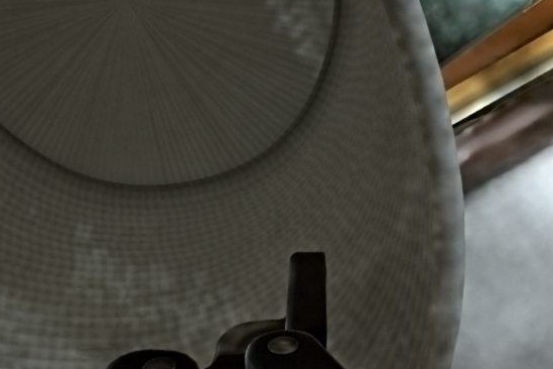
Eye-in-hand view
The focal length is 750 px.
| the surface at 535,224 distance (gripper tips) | 399 millimeters |
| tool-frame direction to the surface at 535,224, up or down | down |
